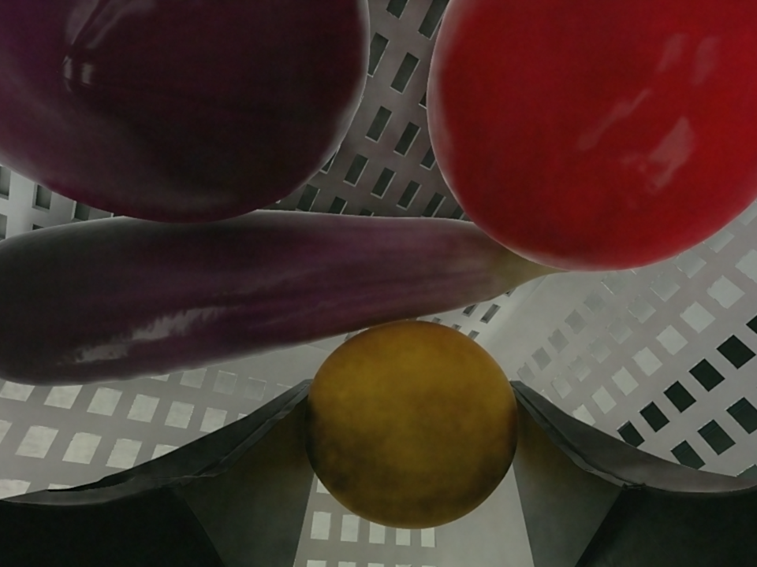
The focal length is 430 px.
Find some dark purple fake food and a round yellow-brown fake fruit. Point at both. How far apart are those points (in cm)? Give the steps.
Dark purple fake food: pixel (180, 288), depth: about 10.5 cm
Round yellow-brown fake fruit: pixel (414, 442), depth: about 10.0 cm
Offset across the image: about 6.7 cm
Depth offset = 10.5 - 10.0 = 0.5 cm
Total distance = sqrt(offset across the image^2 + depth offset^2) = sqrt(6.7^2 + 0.5^2) = 6.7 cm
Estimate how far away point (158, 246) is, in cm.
10.6
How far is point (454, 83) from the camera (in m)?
0.078
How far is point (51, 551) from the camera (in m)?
0.045
